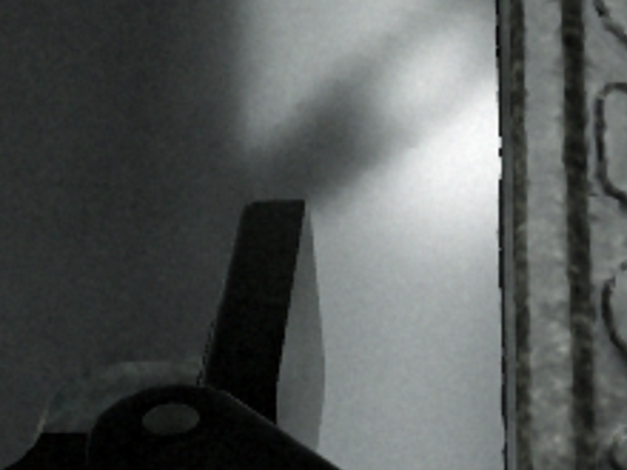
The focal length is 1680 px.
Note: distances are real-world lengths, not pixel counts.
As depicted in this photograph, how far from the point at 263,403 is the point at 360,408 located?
8.7 cm

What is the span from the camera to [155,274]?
0.220 meters

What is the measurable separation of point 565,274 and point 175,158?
63 millimetres

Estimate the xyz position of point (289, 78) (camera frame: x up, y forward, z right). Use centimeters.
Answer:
(2.1, 22.8, -0.3)

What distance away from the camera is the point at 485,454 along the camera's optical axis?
0.208 m

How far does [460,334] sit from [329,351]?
17 mm

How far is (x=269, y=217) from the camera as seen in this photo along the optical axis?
15.3 cm

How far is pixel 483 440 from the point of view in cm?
20.9

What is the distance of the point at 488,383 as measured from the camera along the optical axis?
8.32 inches

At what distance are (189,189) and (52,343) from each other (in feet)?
0.088

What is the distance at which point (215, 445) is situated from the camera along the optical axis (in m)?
0.115

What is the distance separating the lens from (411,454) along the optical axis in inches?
8.23

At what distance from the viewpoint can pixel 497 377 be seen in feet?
0.693

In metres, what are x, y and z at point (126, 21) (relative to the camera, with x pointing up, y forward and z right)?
(0.029, 0.233, -0.025)

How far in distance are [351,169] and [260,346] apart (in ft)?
0.304

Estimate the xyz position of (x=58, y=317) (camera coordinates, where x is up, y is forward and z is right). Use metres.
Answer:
(-0.011, 0.220, -0.033)

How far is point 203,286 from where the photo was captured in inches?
8.63
